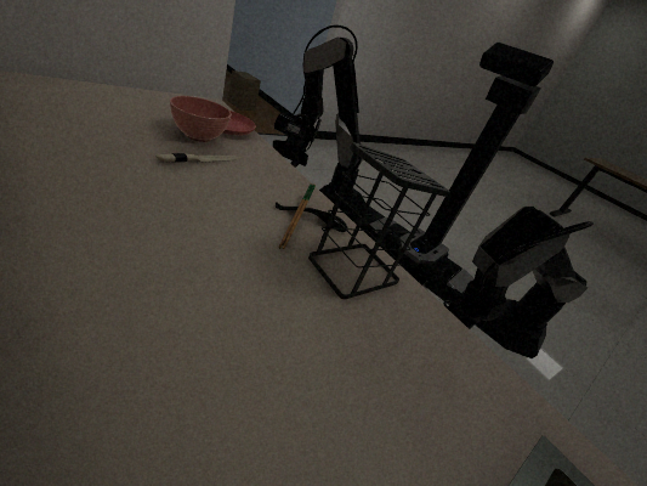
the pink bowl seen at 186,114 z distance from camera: 30.2 inches
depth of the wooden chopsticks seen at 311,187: 29.7 inches
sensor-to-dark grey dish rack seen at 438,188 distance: 19.0 inches
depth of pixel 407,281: 25.0 inches
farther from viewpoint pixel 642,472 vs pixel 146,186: pixel 642,472
